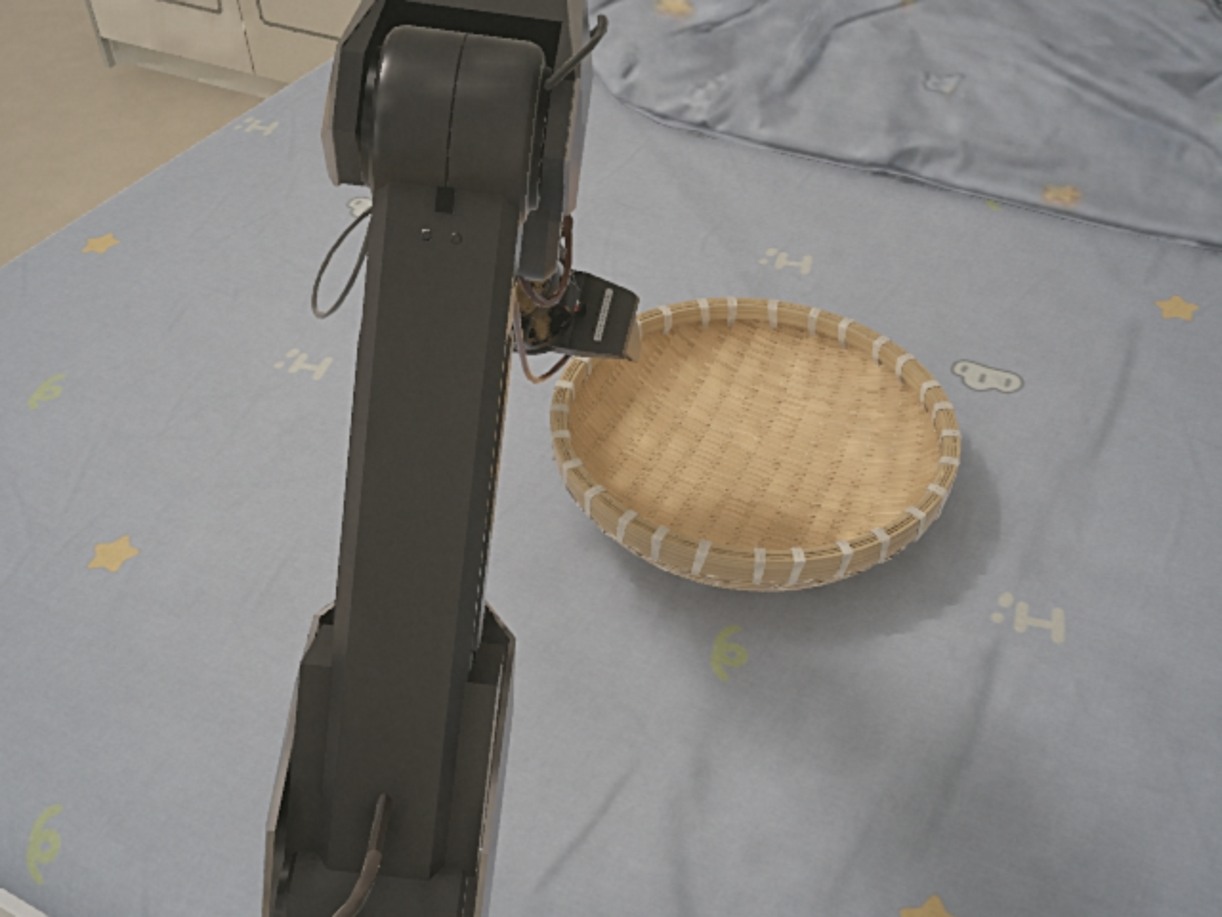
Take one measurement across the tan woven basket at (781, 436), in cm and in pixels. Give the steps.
Actual size ≈ 27.4 cm
Opposite edges: (552, 431), (960, 457)
Size in pixels = √((960 − 552)² + (457 − 431)²) = 409 px
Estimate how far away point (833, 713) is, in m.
0.848
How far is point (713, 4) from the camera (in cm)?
145.8
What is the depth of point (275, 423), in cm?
108.9
